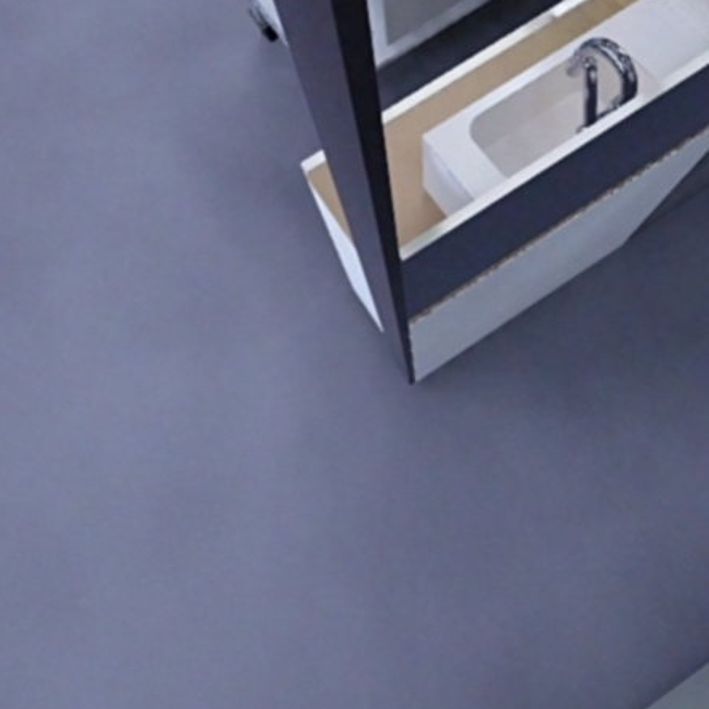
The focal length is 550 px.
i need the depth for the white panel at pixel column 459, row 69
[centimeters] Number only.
60.9
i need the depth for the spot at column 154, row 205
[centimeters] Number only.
113.4
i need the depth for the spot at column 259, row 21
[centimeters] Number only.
108.7
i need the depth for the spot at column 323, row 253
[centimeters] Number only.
106.9
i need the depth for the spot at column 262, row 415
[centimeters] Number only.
102.8
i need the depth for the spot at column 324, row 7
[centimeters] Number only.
15.4
